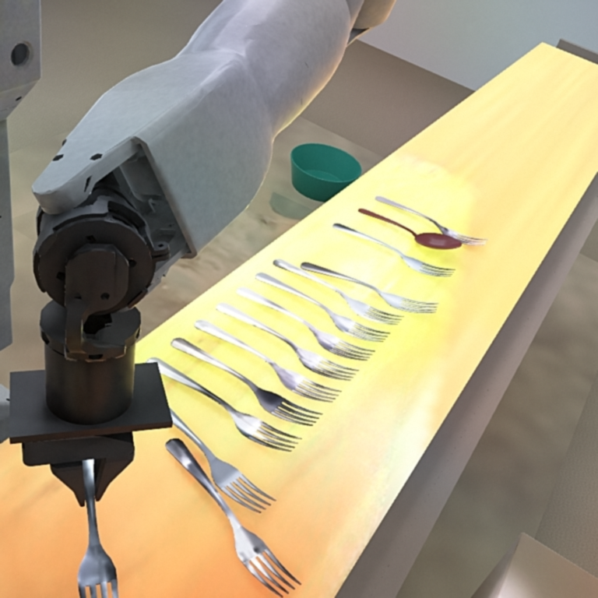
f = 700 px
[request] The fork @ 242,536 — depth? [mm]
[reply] 582 millimeters.
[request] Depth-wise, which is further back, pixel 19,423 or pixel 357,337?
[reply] Pixel 357,337.
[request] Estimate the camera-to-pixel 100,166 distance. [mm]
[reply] 389 millimeters.
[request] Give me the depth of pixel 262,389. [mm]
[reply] 709 millimeters.
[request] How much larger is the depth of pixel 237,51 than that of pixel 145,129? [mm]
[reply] 80 millimeters.
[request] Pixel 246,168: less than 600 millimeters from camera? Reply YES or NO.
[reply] YES.
